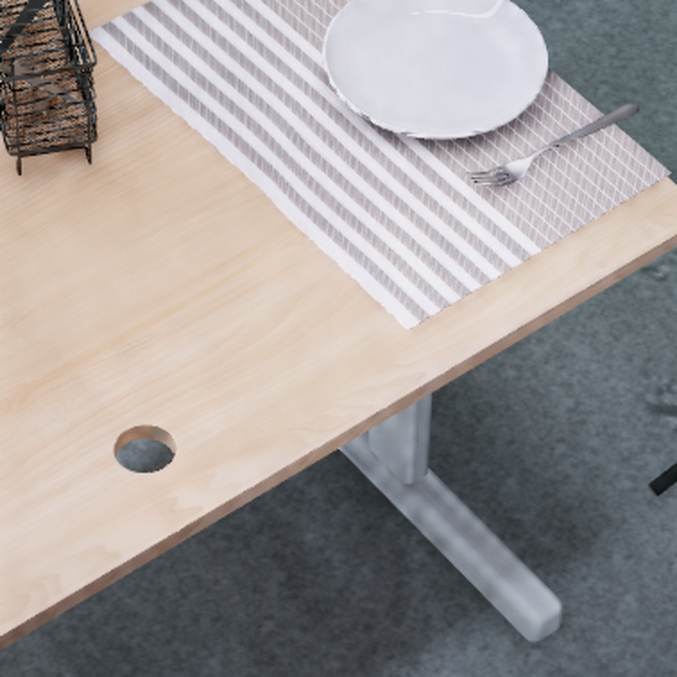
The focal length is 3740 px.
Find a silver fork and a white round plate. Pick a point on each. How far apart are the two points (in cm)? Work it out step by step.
Silver fork: at (522, 169), depth ≈ 329.6 cm
White round plate: at (484, 58), depth ≈ 338.6 cm
Offset in the image plane ≈ 10.8 cm
Depth offset = 338.6 - 329.6 = 9.0 cm
Distance = sqrt(offset in the image plane^2 + depth offset^2) = sqrt(10.8^2 + 9.0^2) = 14.1 cm
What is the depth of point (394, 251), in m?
3.224
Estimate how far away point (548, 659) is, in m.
3.688
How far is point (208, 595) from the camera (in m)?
3.717
